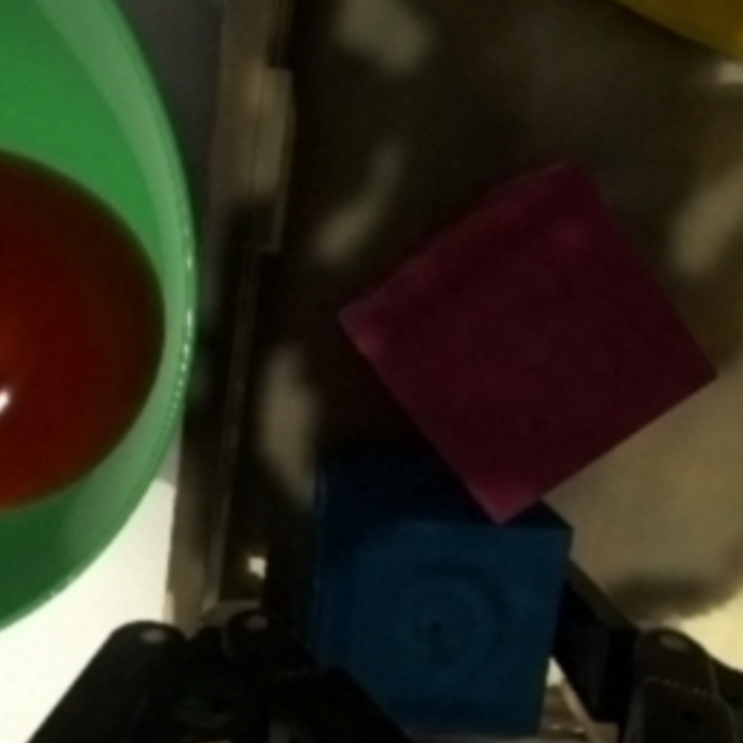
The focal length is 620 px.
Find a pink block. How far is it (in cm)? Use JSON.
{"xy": [522, 362], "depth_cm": 12.9}
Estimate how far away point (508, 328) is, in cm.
12.9
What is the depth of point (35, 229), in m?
0.107
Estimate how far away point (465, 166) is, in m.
0.165
